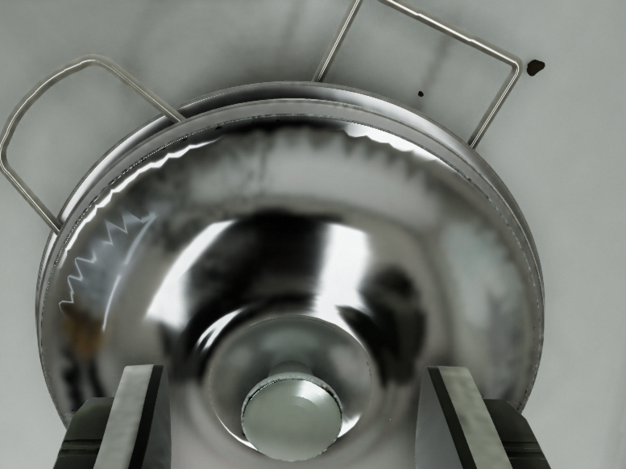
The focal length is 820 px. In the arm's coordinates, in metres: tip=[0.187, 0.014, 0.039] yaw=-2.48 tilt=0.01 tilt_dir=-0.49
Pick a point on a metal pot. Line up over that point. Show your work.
Metal pot: pixel (45, 82)
Spot straight below the gripper: (292, 373)
Gap right in the picture ≈ -0.043 m
Gap up in the picture ≈ 0.052 m
Picture right, in the arm's axes = (cos(yaw), sin(yaw)) = (cos(-2.48), sin(-2.48)) = (-0.789, -0.614)
Picture up, in the arm's axes = (-sin(yaw), cos(yaw)) = (0.614, -0.789)
Move = gap right × picture right + gap up × picture up = -0.043 × (-0.789, -0.614) + 0.052 × (0.614, -0.789) = (0.066, -0.015) m
Target = tip + move = (0.187, 0.014) + (0.066, -0.015) = (0.253, -0.001) m
Length of the move = √(0.066² + (-0.015)²) = 0.068 m
Lined up before the move (within 0.02 m)? 0.068 ≥ 0.02, so no
